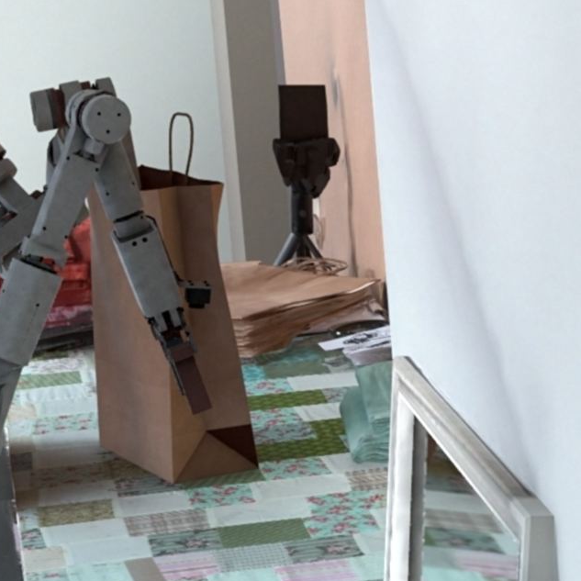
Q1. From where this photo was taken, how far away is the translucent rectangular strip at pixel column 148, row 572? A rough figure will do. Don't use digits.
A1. two hundred eighty-six centimetres

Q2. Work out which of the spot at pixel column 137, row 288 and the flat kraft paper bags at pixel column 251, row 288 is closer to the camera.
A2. the spot at pixel column 137, row 288

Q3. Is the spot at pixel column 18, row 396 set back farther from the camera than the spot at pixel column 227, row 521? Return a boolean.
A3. true

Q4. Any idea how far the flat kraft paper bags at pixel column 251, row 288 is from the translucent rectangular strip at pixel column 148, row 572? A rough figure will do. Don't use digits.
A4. one hundred twenty-two centimetres

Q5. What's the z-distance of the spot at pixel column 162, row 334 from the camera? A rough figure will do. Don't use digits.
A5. two hundred ninety-one centimetres

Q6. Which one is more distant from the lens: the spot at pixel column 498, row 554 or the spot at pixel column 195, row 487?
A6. the spot at pixel column 195, row 487

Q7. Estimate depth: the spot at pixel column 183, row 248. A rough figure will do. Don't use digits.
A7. three hundred twenty-one centimetres

